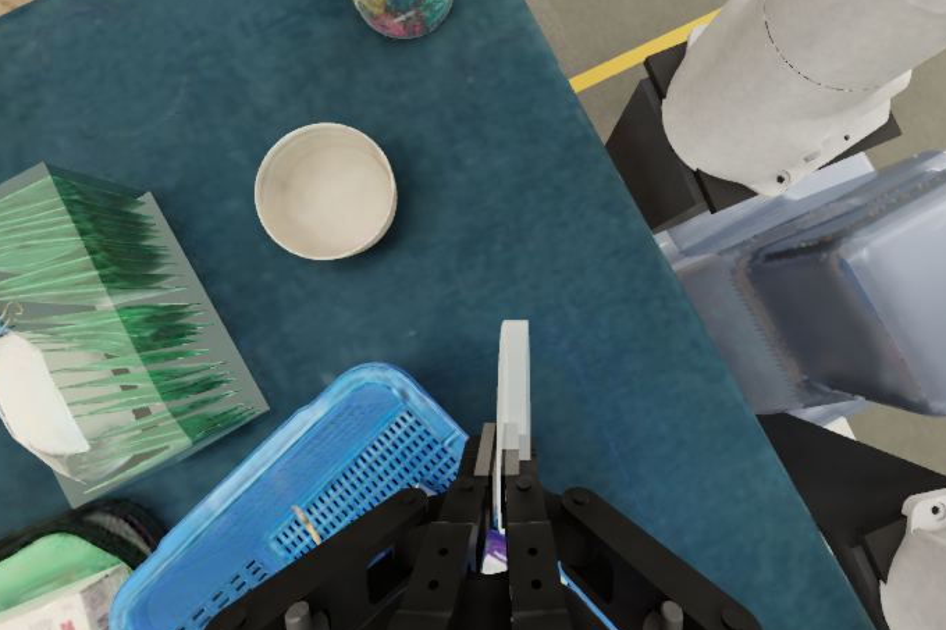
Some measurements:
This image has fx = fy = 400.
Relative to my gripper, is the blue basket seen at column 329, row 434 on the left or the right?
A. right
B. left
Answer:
B
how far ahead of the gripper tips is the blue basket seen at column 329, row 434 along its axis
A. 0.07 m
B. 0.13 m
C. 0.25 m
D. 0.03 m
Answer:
B
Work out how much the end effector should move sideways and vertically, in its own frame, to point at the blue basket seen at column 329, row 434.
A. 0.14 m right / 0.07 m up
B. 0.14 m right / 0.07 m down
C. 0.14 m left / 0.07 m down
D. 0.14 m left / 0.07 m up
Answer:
C
